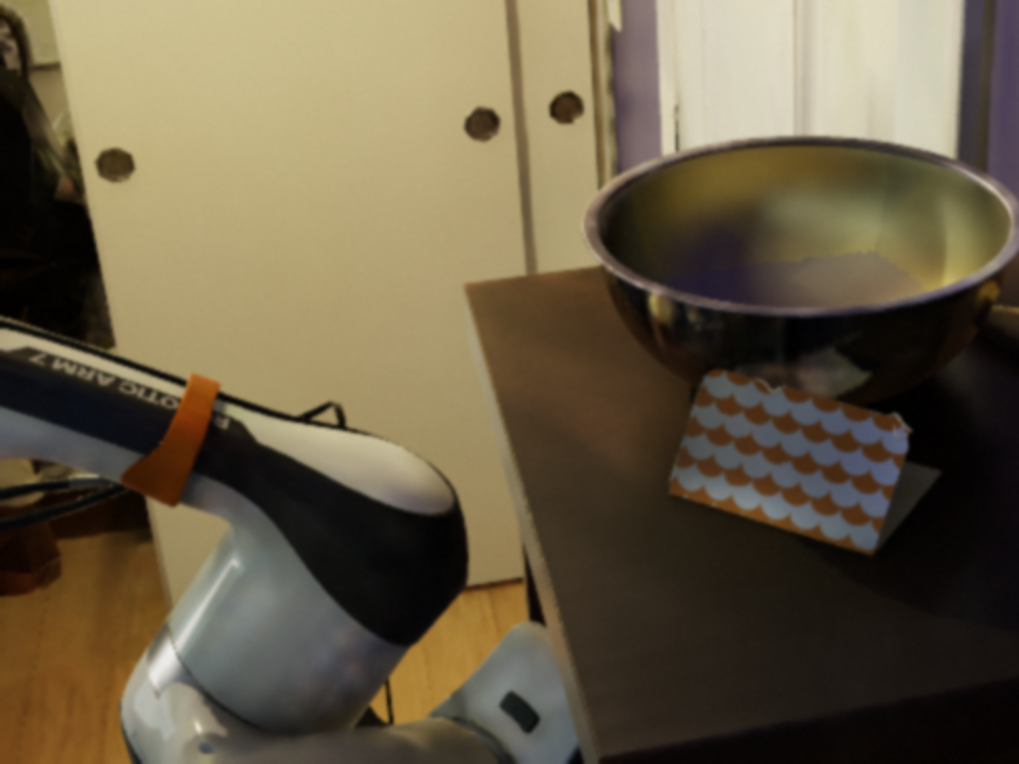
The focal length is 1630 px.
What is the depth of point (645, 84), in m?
2.471
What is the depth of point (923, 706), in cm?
55.3
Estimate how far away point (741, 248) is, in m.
0.817
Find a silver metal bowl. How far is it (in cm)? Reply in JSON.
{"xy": [691, 277], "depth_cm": 80.1}
